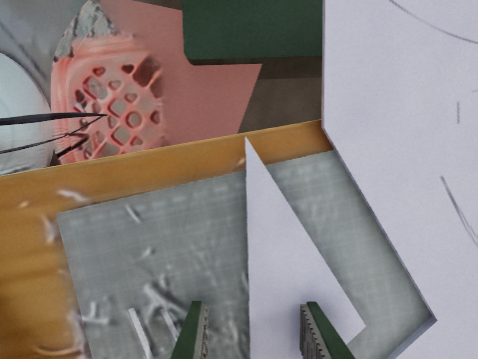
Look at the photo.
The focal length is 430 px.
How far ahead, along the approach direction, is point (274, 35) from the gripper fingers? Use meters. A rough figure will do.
About 0.38 m along the axis.
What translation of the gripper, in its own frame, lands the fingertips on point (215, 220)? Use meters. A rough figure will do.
It's 0.02 m left, 0.05 m up and 0.01 m forward.
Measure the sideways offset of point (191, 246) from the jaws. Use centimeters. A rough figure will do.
From here, 3 cm left.
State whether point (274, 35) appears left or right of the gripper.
Right, as far as I can tell.
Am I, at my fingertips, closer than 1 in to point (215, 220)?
nope
